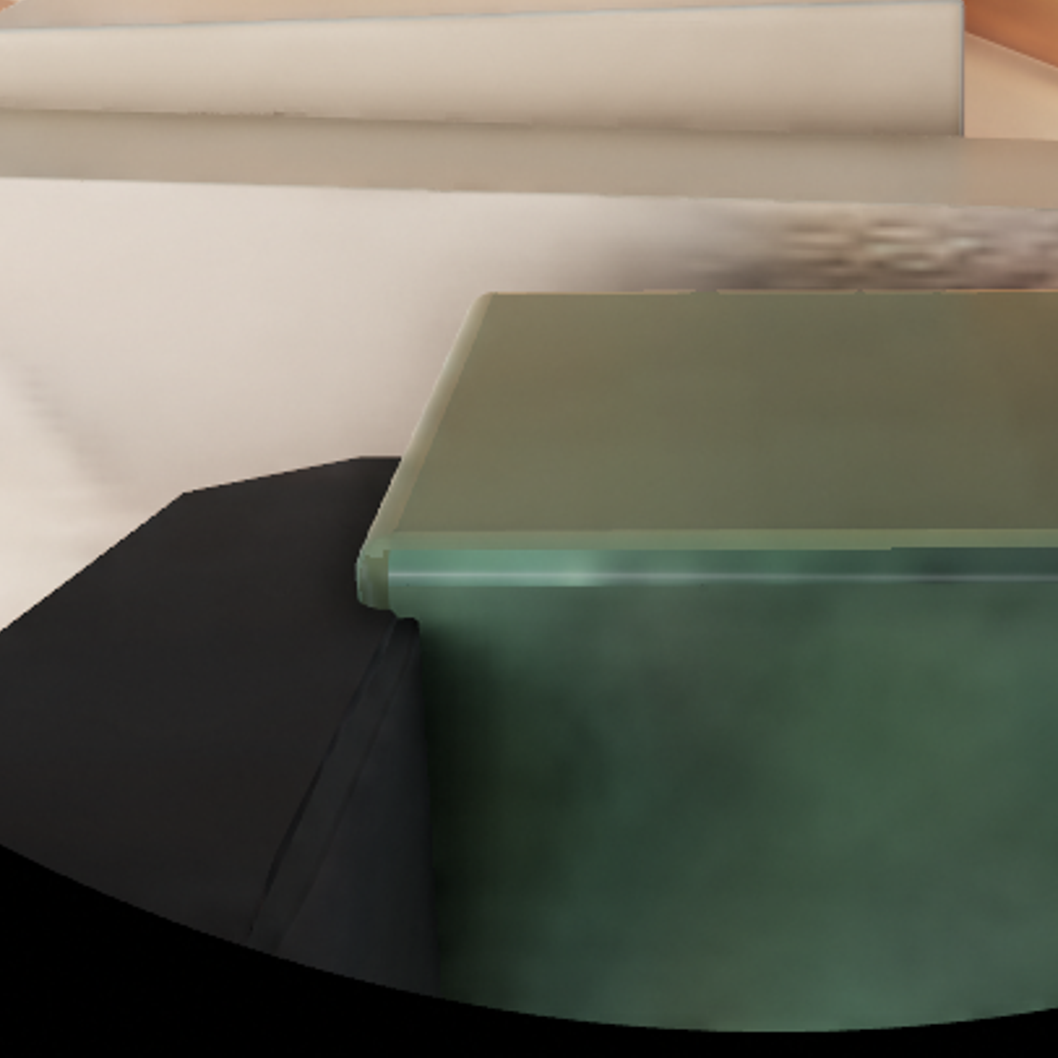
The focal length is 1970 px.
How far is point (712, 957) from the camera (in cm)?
7.2
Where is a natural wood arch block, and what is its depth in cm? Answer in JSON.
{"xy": [897, 14], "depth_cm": 11.8}
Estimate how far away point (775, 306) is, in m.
0.091
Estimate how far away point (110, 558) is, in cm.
7.2
